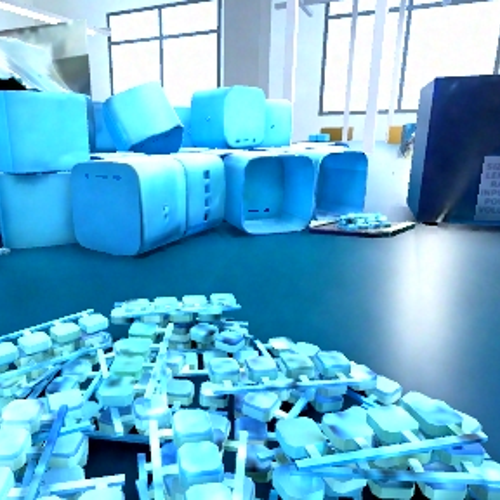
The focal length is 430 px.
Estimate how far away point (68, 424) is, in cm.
12.6
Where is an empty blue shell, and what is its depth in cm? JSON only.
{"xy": [280, 188], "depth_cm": 47.5}
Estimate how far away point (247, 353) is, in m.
0.186
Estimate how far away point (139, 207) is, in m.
0.329
